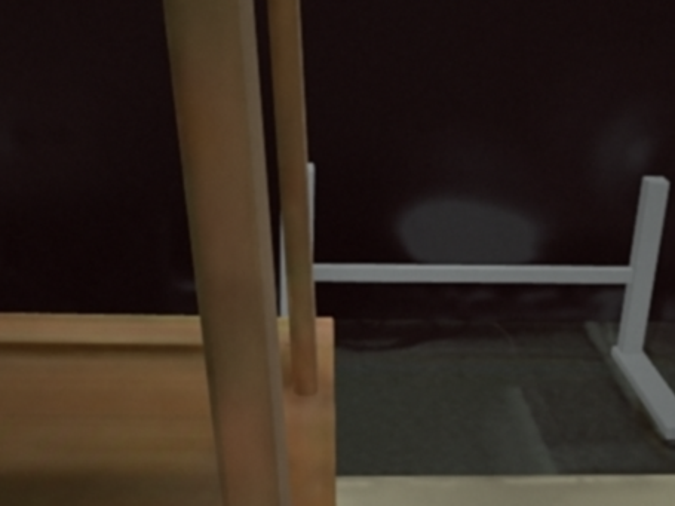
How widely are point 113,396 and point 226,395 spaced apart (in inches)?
6.99

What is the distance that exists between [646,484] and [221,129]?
1.859 ft

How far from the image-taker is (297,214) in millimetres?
243

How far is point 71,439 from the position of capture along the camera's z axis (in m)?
0.249

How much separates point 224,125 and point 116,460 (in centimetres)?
17.2

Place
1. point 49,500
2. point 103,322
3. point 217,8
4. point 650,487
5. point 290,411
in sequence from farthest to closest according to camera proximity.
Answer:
point 650,487
point 103,322
point 290,411
point 49,500
point 217,8

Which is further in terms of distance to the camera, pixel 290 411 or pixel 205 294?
pixel 290 411

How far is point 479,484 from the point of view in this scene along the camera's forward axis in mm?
586

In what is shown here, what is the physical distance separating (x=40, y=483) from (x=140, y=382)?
52 millimetres

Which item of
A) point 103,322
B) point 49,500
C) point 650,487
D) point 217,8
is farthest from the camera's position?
point 650,487

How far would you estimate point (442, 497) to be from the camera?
0.572 m

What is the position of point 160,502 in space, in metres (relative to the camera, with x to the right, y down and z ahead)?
(-0.044, 0.061, 0.225)

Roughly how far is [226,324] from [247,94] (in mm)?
25

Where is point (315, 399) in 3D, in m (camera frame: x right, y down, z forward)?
(-0.006, 0.043, 0.264)

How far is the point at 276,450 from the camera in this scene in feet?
0.361

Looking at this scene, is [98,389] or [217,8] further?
[98,389]

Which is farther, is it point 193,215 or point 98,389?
point 98,389

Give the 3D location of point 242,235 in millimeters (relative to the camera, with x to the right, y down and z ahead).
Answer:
(-10, -2, 95)

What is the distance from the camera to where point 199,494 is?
0.228 metres

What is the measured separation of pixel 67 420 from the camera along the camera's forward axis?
257 millimetres

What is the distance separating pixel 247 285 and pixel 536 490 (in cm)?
52.4

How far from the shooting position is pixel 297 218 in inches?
9.58

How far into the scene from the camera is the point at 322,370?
28.0 centimetres
